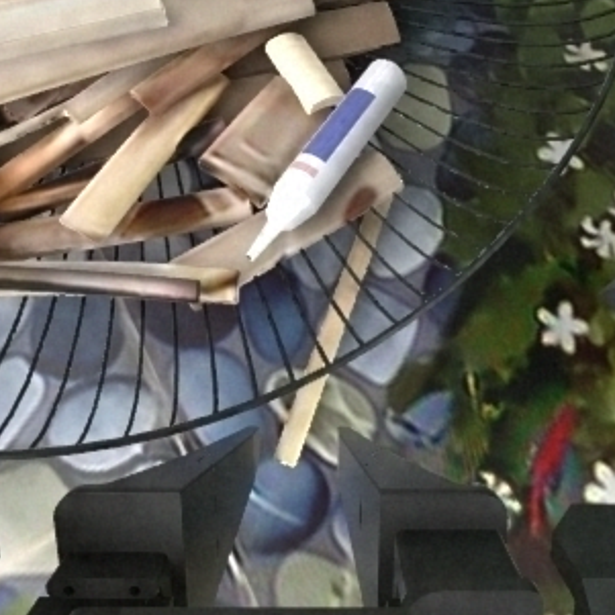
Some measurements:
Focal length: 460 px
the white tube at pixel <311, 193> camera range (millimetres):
160
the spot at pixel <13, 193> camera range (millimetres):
179
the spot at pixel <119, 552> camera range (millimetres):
115
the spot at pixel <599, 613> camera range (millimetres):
83
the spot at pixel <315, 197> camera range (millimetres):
161
